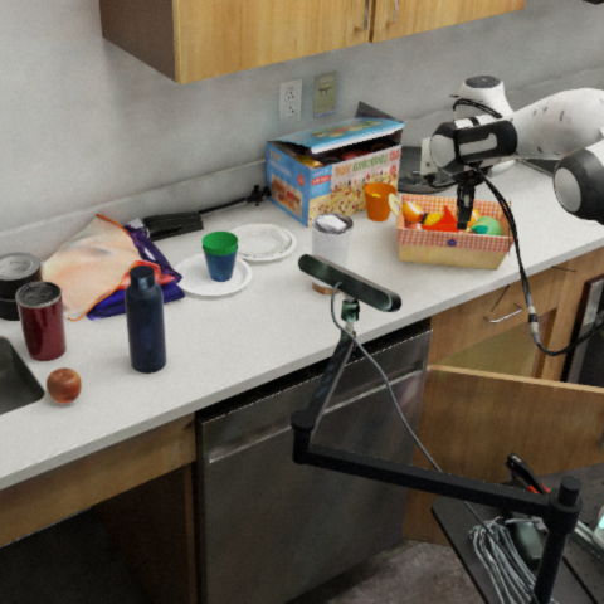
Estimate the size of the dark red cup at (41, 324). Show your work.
True size ≈ 15.8 cm
Endpoints: (37, 282), (45, 360)
Apparent size = √((45 - 37)² + (360 - 282)²) = 78 px
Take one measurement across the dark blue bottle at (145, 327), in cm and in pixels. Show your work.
True size ≈ 7.1 cm
Endpoints: (127, 329), (164, 327)
Apparent size = √((164 - 127)² + (329 - 327)²) = 37 px
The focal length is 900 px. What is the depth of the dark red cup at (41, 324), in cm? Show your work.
Distance = focal length · true size / apparent size = 900 · 15.8 / 78 = 182.3 cm
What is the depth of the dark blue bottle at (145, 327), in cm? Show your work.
Distance = focal length · true size / apparent size = 900 · 7.1 / 37 = 172.7 cm
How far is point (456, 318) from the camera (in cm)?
204.9
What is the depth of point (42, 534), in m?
2.55
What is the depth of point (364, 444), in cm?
206.0
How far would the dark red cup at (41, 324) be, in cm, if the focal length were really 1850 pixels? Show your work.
Distance = focal length · true size / apparent size = 1850 · 15.8 / 78 = 374.7 cm
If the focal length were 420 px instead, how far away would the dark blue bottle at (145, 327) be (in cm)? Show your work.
Distance = focal length · true size / apparent size = 420 · 7.1 / 37 = 80.6 cm
